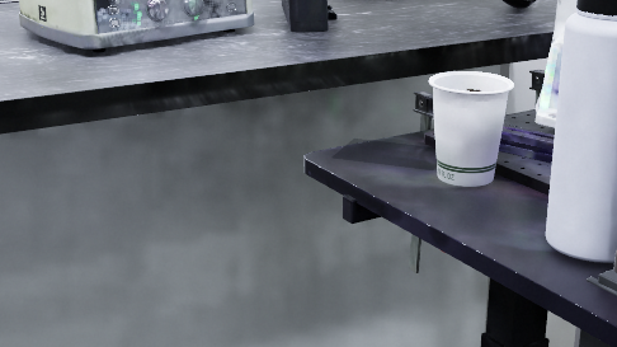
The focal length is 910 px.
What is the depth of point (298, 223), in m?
1.872
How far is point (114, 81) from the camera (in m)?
1.098
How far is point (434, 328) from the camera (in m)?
2.133
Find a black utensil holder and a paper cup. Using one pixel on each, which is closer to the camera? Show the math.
Black utensil holder: at (301, 8), depth ~ 134.6 cm
Paper cup: at (476, 155), depth ~ 97.1 cm
Comparison: 97.1 < 134.6
Closer: paper cup
